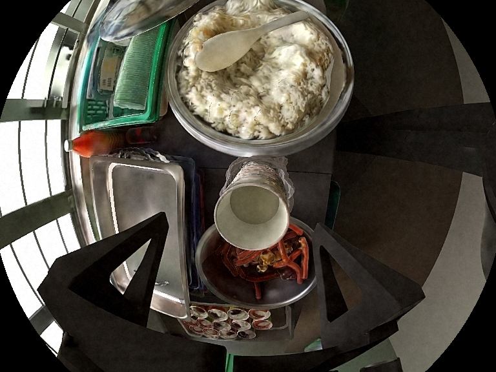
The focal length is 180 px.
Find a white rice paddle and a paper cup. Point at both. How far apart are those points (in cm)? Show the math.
White rice paddle: at (239, 41), depth ~ 26.8 cm
Paper cup: at (254, 221), depth ~ 25.8 cm
Gap in the image plane ~ 33.8 cm
Depth gap = 26.8 - 25.8 = 1.0 cm
Distance = sqrt(gap in the image plane**2 + depth gap**2) = sqrt(33.8**2 + 1.0**2) = 33.8 cm
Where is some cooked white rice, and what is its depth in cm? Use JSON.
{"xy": [298, 58], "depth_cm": 27.2}
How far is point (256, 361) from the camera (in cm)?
5.2
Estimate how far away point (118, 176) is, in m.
0.43
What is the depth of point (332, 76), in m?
0.36
